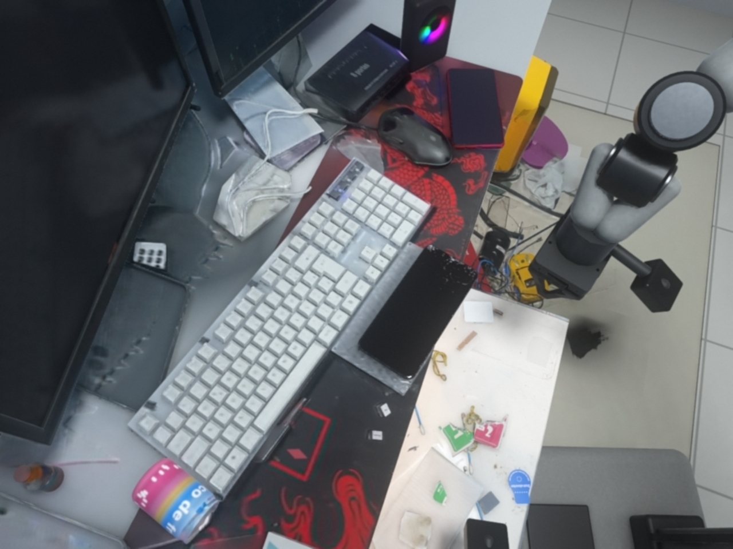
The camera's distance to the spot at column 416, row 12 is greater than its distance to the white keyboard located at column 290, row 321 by 103 mm.
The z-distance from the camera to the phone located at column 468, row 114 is 762 mm.
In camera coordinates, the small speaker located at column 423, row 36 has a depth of 749 mm.
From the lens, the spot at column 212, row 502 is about 503 mm away.
